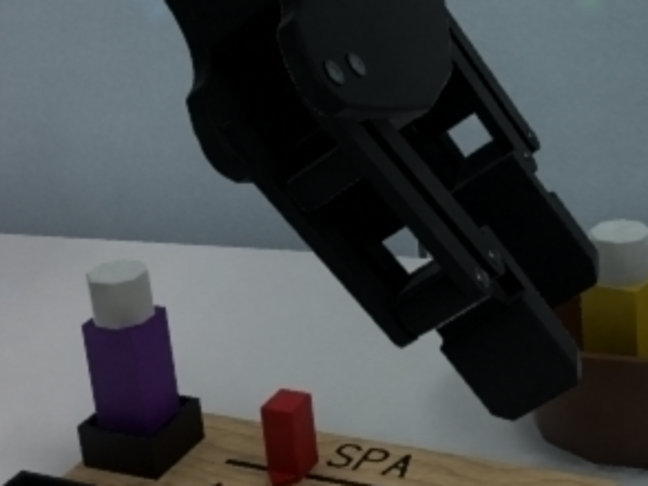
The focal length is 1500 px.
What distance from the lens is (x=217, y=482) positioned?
483mm

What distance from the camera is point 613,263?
18.85 inches

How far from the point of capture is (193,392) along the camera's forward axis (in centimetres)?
56.7

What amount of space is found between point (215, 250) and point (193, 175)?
0.120 ft

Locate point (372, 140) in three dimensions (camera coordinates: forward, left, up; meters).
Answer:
(0.236, -0.008, 0.016)

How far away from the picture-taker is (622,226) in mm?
486

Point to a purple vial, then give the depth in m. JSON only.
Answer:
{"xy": [120, 334], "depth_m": 0.478}

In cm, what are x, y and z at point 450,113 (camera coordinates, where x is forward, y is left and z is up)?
(29.4, -2.5, 2.6)

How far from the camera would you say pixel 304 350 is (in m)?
0.591

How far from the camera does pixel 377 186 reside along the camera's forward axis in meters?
0.233

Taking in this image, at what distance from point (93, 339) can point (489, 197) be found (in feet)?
0.731

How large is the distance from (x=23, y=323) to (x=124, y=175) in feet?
0.337

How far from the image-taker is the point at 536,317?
252mm

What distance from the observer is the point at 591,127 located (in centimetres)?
61.7

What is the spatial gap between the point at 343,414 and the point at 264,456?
2.03 inches
